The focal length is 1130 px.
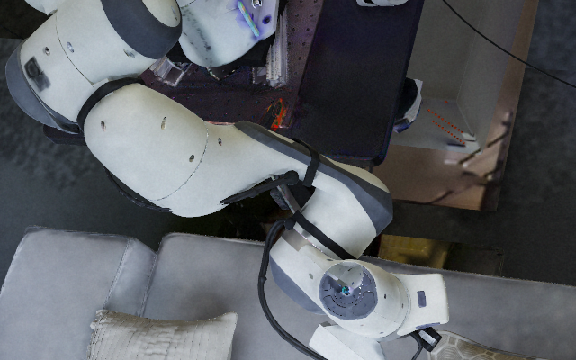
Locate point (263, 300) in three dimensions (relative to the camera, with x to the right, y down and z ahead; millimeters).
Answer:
(-32, 153, 1440)

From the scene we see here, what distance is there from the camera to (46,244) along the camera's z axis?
2.100 m

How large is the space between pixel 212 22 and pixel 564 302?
0.701 meters

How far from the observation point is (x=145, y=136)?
1.198m

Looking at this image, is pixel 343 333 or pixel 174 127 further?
pixel 343 333

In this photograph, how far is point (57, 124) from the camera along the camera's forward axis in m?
1.249

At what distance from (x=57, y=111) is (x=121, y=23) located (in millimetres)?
135

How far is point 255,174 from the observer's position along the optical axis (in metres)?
1.294

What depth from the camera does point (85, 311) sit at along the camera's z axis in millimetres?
1991

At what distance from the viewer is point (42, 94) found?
4.063ft

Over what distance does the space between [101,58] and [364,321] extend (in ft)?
1.432

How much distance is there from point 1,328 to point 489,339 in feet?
2.878

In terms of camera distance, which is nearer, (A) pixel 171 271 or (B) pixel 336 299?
(B) pixel 336 299

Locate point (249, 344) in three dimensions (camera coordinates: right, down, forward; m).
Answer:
(-0.065, 0.279, 1.921)

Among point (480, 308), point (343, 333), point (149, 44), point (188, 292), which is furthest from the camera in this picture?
point (188, 292)

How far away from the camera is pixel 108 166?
4.020 feet

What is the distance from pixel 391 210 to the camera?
55.74 inches

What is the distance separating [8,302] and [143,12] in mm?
1038

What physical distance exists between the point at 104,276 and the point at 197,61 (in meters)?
0.483

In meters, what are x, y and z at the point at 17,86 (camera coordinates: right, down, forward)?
(-0.298, -0.103, 1.247)

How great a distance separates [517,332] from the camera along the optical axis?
1.762 meters

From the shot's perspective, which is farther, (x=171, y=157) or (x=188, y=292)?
(x=188, y=292)

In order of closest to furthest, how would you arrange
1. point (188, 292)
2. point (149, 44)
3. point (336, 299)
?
point (149, 44) < point (336, 299) < point (188, 292)
